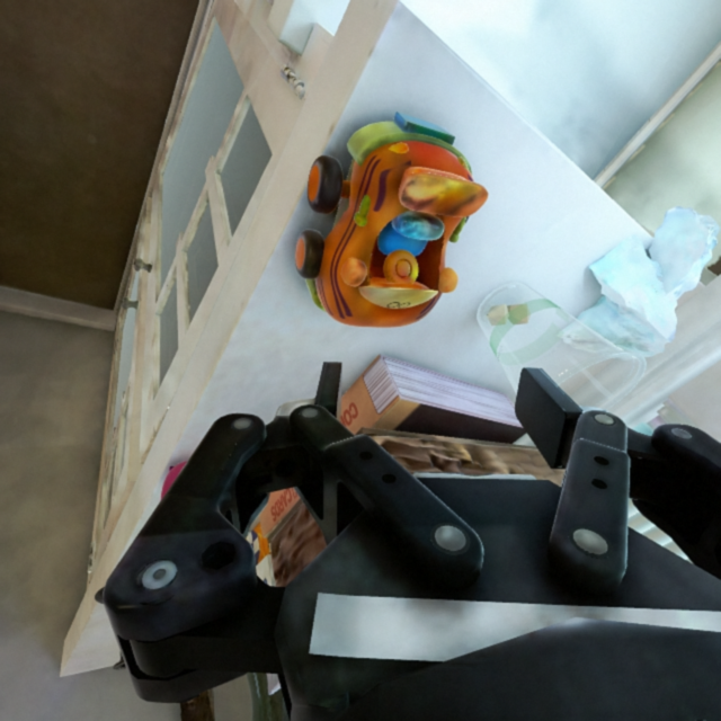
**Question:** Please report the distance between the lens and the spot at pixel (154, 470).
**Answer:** 42.2 centimetres

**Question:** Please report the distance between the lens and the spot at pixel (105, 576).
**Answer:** 55.3 centimetres

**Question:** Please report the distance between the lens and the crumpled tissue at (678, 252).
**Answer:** 35.1 centimetres

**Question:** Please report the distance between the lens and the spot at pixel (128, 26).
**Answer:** 94.8 centimetres

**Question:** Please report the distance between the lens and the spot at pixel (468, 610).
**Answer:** 6.5 centimetres

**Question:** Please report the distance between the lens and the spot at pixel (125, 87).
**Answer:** 102.5 centimetres

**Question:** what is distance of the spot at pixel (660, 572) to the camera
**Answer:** 7.4 centimetres

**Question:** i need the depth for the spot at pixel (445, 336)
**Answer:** 37.5 centimetres

